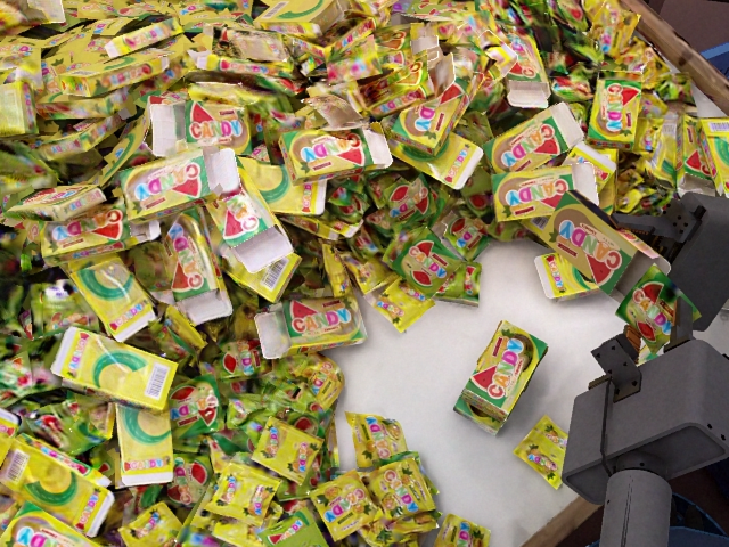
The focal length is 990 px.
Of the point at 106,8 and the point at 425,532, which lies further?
the point at 106,8

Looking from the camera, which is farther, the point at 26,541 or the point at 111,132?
the point at 111,132

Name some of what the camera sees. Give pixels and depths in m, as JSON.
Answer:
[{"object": "green sachet", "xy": [645, 313], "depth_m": 0.878}, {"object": "yellow candy sachet", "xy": [367, 429], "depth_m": 1.110}]

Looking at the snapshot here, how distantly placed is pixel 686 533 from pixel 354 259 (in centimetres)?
69.8

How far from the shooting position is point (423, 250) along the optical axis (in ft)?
3.828

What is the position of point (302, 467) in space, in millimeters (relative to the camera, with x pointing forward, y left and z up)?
(1043, 65, -204)

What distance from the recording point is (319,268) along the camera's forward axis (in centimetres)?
114.4

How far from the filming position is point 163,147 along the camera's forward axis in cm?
104.0

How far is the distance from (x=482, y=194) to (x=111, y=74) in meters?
0.448

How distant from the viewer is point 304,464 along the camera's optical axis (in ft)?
3.428

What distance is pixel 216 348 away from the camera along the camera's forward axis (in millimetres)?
1109

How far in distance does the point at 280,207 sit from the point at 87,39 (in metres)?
0.311

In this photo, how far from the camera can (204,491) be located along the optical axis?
1054 millimetres

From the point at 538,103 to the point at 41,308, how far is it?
0.627 m

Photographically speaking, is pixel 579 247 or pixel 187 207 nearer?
pixel 579 247

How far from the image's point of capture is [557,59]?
1275 millimetres

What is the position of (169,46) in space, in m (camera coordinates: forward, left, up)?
(1.151, 0.226, 0.263)

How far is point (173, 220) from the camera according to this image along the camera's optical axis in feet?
3.445
